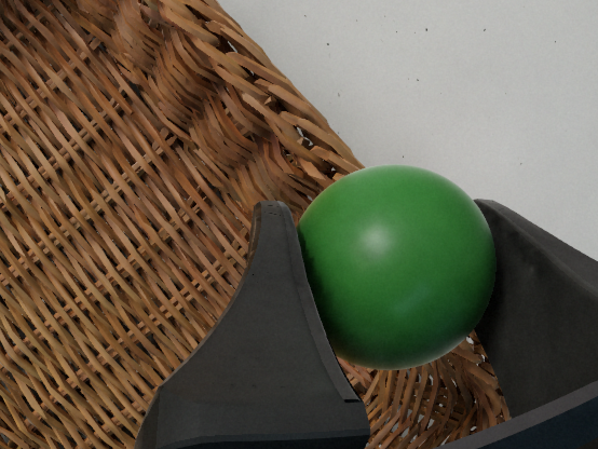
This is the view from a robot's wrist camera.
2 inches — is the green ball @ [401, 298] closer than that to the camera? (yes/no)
No.

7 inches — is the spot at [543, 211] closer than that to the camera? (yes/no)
No.

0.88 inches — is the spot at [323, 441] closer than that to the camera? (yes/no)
No.

